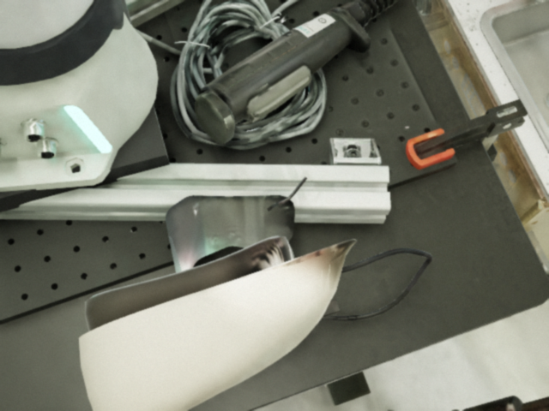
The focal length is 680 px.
Q: I need to know: is pixel (x=284, y=76) nearer the camera than the curved shell @ (x=277, y=293) is?
A: no
Q: Camera-to-pixel (x=228, y=313) range?
A: 42.1 centimeters
Q: So how far away from us is the black handheld controller @ (x=226, y=92) in this picture?
A: 56.1 centimeters
Q: Guess how far pixel (x=301, y=92) is from the lens.
A: 62.0 centimeters
Q: Find the distance between pixel (x=489, y=167) and the camera.
A: 62.9 centimeters
Q: Which has the larger distance to the camera, pixel (x=153, y=403) or pixel (x=489, y=290)?
A: pixel (x=489, y=290)
